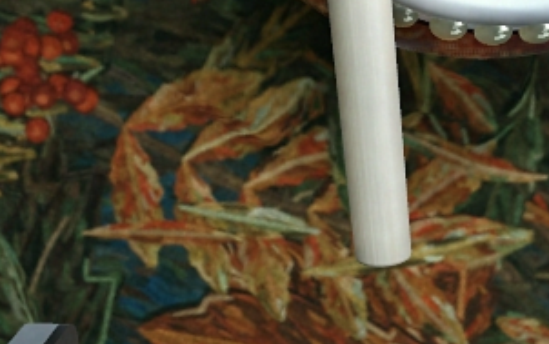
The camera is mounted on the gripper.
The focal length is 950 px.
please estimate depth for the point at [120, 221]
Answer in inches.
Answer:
Maybe 15.1 in.
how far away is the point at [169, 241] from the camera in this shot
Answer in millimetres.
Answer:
It's 384 mm away.
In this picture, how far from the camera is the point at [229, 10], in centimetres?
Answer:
36.1 cm, roughly.
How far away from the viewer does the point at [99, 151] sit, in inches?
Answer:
Maybe 14.8 in.
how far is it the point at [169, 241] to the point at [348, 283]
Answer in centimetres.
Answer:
Around 7.4 cm, point to point.
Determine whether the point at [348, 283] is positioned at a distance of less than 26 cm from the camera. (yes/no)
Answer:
No
